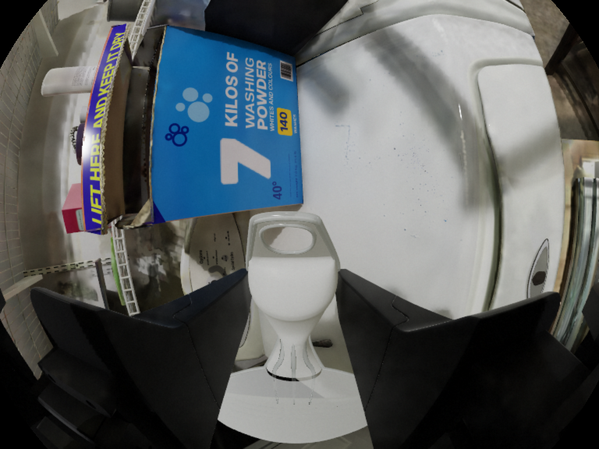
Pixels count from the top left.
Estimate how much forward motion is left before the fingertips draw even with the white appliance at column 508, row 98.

around 4.3 in

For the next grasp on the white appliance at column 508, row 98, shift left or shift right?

right

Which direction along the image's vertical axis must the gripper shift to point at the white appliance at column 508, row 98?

up

